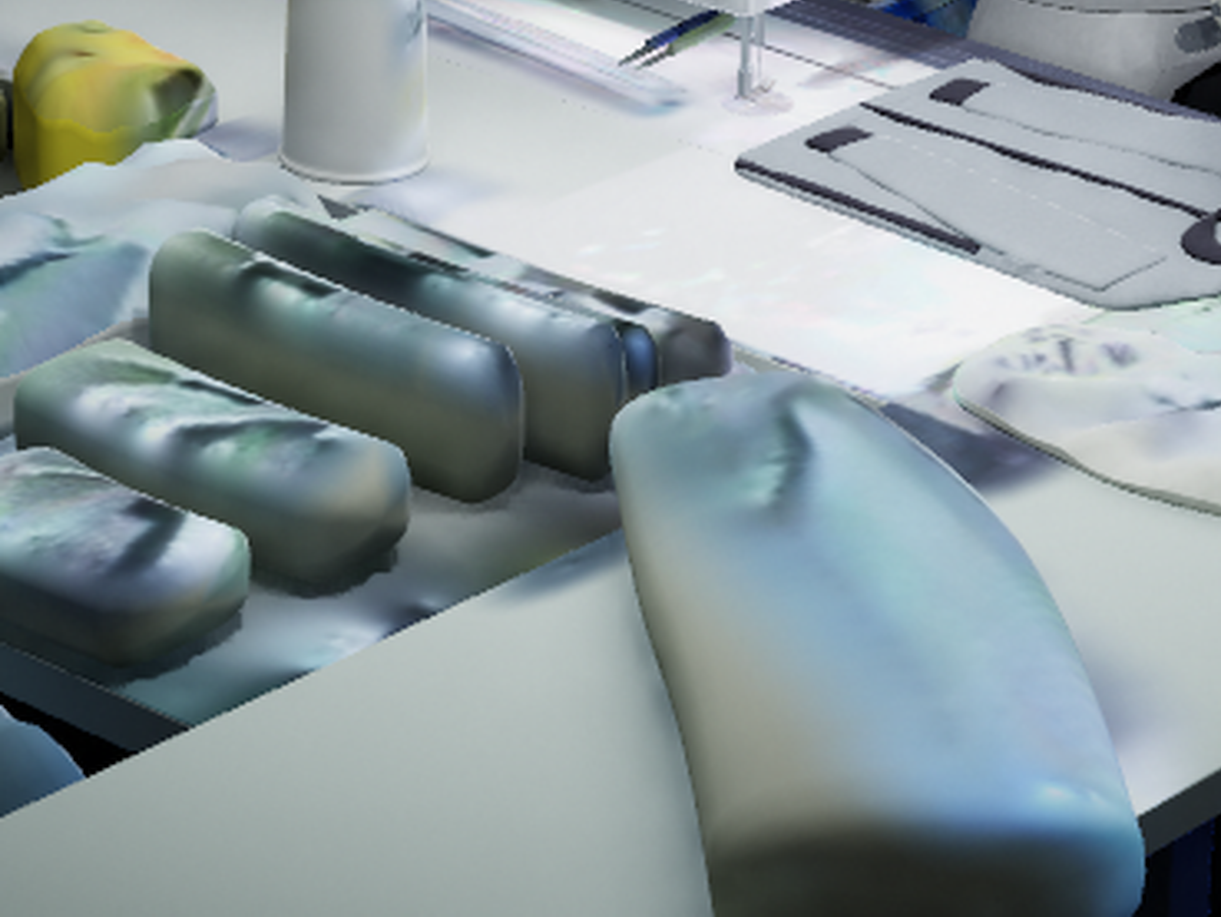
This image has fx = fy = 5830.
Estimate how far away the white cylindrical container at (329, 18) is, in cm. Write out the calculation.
True span ≈ 9.4 cm
Edge pixels: (284, 56), (426, 56)
Span in pixels = 426 - 284 = 142 px
Distance from the camera = focal length * true span / span in pixels = 5830 * 9.4 / 142 = 385.9 cm
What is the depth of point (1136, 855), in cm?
293.6
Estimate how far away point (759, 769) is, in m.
2.95
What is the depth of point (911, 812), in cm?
290.4
